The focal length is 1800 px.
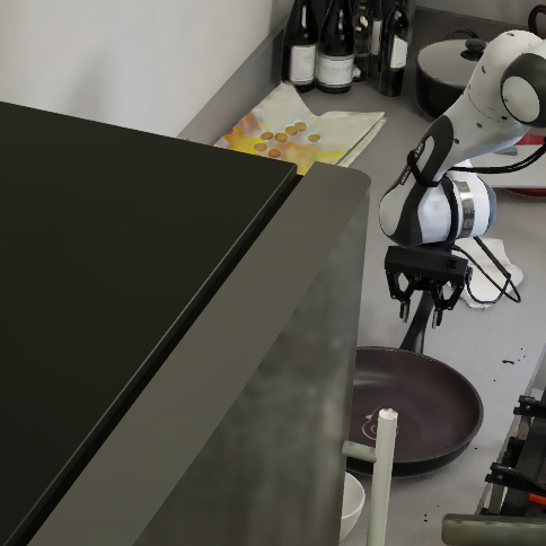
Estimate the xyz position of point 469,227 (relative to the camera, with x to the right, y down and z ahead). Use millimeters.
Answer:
(307, -71, 2823)

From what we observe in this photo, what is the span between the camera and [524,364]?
10.147 feet

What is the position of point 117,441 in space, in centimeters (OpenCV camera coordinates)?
(-12.4, 13.5, 143.6)

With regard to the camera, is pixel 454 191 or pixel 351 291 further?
pixel 454 191

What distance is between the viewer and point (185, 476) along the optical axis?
141.0 cm

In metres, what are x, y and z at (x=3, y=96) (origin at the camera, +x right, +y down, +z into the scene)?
(-0.406, -0.267, 2.711)

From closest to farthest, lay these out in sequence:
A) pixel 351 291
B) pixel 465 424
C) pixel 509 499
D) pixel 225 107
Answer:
pixel 351 291 → pixel 509 499 → pixel 465 424 → pixel 225 107

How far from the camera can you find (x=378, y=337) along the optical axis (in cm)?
313.6

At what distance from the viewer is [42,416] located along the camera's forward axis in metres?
1.467

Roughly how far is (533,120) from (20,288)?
3.450 ft

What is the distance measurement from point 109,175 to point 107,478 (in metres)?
0.501

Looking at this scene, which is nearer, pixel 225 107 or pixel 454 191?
pixel 454 191

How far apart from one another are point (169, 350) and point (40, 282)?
15.1 cm

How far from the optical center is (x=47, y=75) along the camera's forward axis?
2.851m

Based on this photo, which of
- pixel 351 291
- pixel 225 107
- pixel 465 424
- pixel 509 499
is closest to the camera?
pixel 351 291

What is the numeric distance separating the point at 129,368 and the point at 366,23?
250.6 cm

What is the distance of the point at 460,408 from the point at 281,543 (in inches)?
47.65

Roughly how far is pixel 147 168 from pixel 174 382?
388 mm

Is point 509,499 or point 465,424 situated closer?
point 509,499

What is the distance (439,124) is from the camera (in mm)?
2679

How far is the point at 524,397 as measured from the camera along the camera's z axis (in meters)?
2.859

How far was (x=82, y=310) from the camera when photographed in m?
1.605

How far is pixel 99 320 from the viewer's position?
1.593 metres
